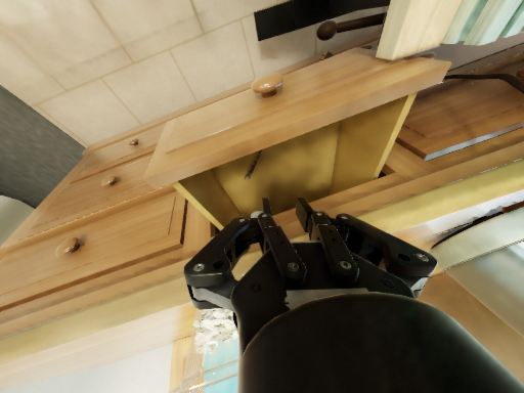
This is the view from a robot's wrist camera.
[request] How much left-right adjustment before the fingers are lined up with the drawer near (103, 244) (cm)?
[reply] 35.1 centimetres to the left
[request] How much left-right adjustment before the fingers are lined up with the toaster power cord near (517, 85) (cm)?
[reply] 32.1 centimetres to the right
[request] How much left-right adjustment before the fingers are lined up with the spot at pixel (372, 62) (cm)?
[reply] 11.1 centimetres to the right
